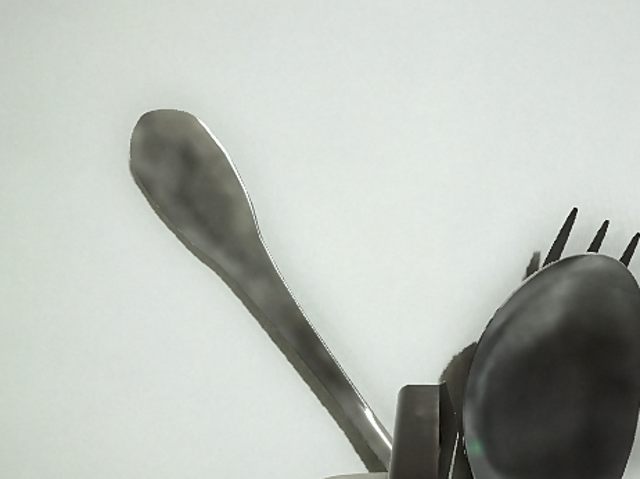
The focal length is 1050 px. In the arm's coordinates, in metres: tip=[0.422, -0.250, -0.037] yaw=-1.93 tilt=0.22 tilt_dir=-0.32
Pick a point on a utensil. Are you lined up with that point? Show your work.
Utensil: at (190, 180)
Going straight down, the gripper lands at: (568, 384)
Offset right in the picture: about -0.077 m
Offset up in the picture: about 0.038 m
Picture right, in the arm's axes = (cos(yaw), sin(yaw)) = (cos(-1.93), sin(-1.93)) = (-0.352, -0.936)
Picture up, in the arm's axes = (-sin(yaw), cos(yaw)) = (0.936, -0.352)
Move = offset right * picture right + offset up * picture up = -0.077 * (-0.352, -0.936) + 0.038 * (0.936, -0.352) = (0.063, 0.059) m
Target = tip + move = (0.422, -0.250) + (0.063, 0.059) = (0.485, -0.191) m
Distance to move = sqrt(0.063^2 + 0.059^2) = 0.086 m
Lined up (within 0.02 m)? 0.086 >= 0.02, so no
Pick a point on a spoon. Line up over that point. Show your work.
Spoon: at (545, 418)
Going straight down, the gripper lands at: (568, 384)
Offset right in the picture: about -0.005 m
Offset up in the picture: about -0.007 m
Picture right, in the arm's axes = (cos(yaw), sin(yaw)) = (cos(-1.93), sin(-1.93)) = (-0.352, -0.936)
Picture up, in the arm's axes = (-sin(yaw), cos(yaw)) = (0.936, -0.352)
Move = offset right * picture right + offset up * picture up = -0.005 * (-0.352, -0.936) + (-0.007) * (0.936, -0.352) = (-0.005, 0.007) m
Target = tip + move = (0.422, -0.250) + (-0.005, 0.007) = (0.417, -0.243) m
Distance to move = sqrt((-0.005)^2 + 0.007^2) = 0.009 m
Lined up before moving (within 0.02 m)? 0.009 < 0.02, so yes
